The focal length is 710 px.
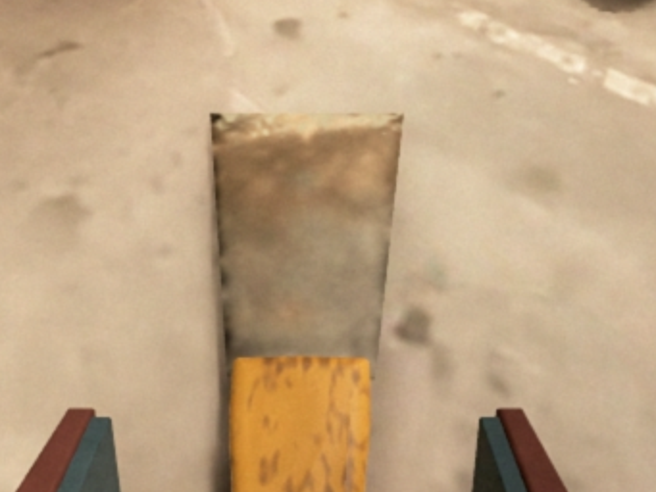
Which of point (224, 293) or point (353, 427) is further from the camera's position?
point (224, 293)

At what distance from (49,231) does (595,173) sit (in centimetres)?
15.9

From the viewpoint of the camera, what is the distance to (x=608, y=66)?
0.774 feet

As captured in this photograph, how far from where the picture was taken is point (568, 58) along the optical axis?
0.781ft

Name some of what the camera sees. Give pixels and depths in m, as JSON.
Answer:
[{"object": "metal scraper", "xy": [287, 237], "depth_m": 0.192}]

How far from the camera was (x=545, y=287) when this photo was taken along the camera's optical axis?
0.19 meters

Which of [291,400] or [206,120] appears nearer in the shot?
[291,400]

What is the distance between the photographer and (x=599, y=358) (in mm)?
178

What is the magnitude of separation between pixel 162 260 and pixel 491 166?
0.10m

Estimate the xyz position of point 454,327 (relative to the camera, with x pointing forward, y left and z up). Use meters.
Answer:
(0.182, -0.032, -0.020)

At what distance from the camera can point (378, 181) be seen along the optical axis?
0.20 meters

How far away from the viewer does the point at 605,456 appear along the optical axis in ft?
0.54

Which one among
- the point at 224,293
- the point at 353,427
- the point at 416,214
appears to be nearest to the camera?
the point at 353,427

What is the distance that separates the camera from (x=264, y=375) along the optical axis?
0.16m

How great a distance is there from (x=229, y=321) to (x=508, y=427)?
8.2 cm

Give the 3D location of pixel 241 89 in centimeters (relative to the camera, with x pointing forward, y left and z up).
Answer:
(22.9, 2.8, 5.1)

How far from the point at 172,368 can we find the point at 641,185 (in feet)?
0.47

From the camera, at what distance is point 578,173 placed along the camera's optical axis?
0.21 metres
